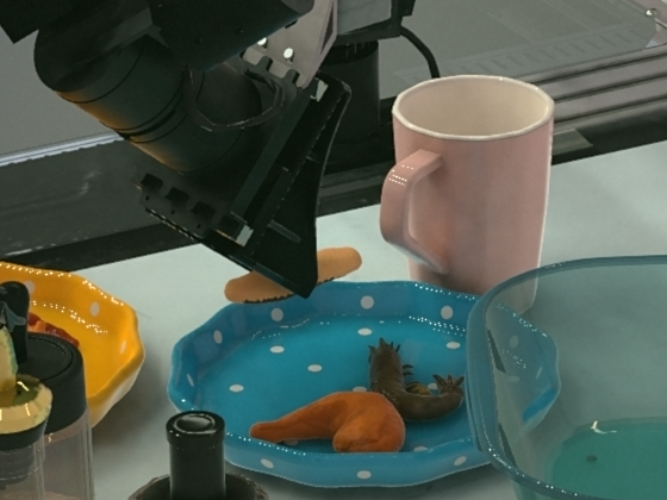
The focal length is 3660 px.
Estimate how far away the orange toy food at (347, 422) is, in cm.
180.3
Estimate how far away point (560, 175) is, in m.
2.10
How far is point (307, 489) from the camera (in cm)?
176.7
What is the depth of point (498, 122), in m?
1.95
